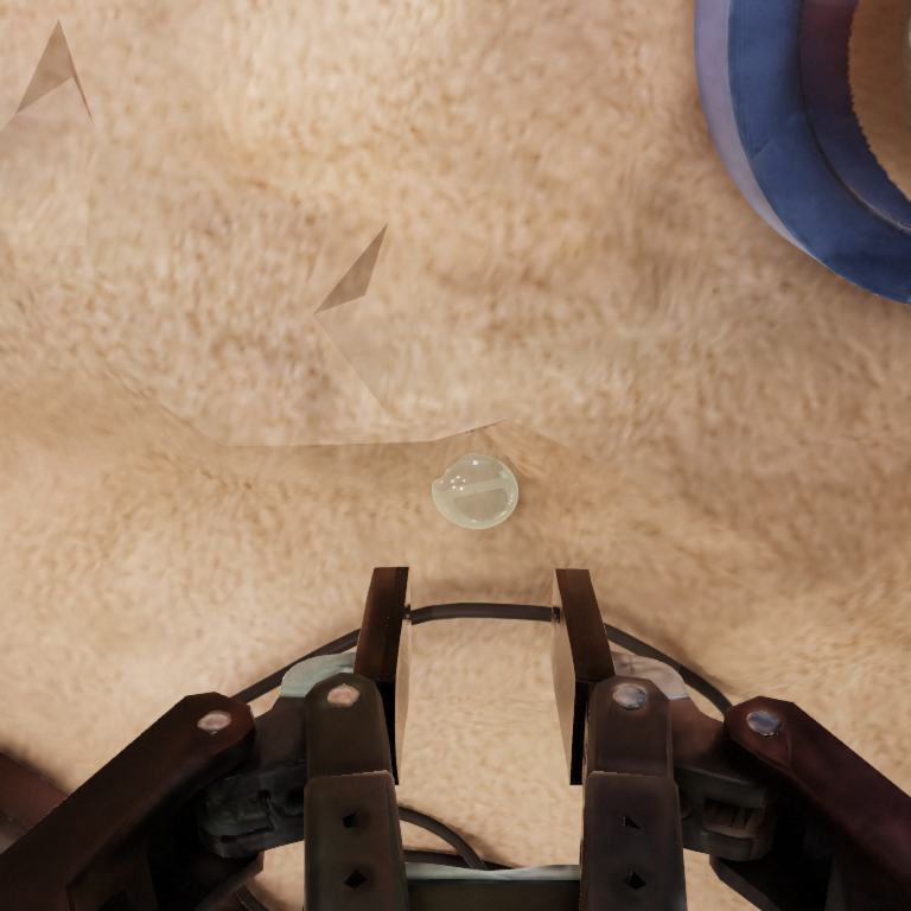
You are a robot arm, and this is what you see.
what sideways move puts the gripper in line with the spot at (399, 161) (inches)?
That's 0.6 in to the left.
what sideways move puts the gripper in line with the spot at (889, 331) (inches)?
That's 3.6 in to the right.
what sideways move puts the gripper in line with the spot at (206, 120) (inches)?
That's 2.2 in to the left.
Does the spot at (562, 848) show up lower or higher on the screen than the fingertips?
In the shot, the spot at (562, 848) appears lower than the fingertips.
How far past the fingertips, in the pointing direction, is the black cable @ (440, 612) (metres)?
I'd say 0.030 m.
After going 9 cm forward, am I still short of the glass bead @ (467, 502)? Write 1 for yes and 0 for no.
0
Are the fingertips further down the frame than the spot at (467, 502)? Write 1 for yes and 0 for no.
1.
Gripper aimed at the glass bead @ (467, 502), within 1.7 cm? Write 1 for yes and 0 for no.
1
